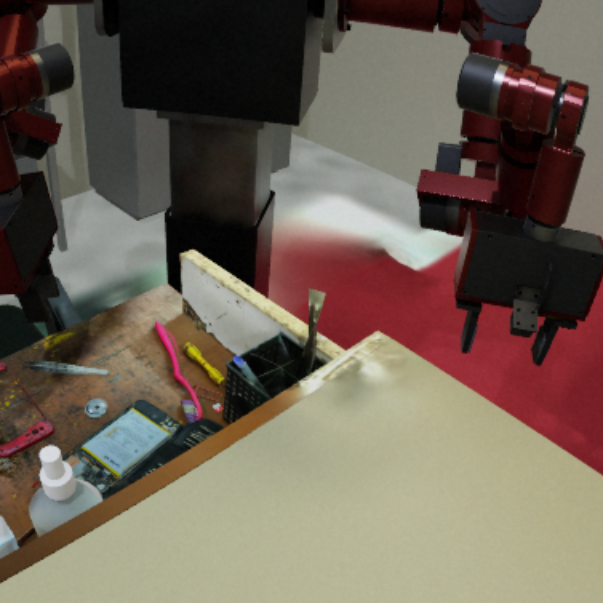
Any idea how far the spot at pixel (221, 101) is from the opened black phone at (107, 451)?
[A] 524 mm
[B] 279 mm
-> [A]
Does the gap between the lens and the spot at pixel (250, 391) exceed 360 mm?
[A] Yes
[B] No
-> [A]
For this image, determine the depth of the spot at pixel (472, 99).
[A] 323 mm
[B] 529 mm
[C] 1425 mm
[D] 869 mm
-> [B]
Could you check if the spot at pixel (552, 221) is closer to the camera than 240 mm?
[A] No
[B] Yes
-> [A]
Could you work out the distance between the spot at pixel (0, 547) and the spot at pixel (472, 99)?
[A] 395 mm
[B] 557 mm
-> [B]
Work out how far the opened black phone at (107, 451) is from the camera's viewpoint.
[A] 148 mm
[B] 307 mm
[C] 640 mm
-> [C]
Looking at this photo, would you say the spot at pixel (0, 547) is nearer to the camera than the spot at pixel (208, 138)?
[A] No
[B] Yes
-> [B]
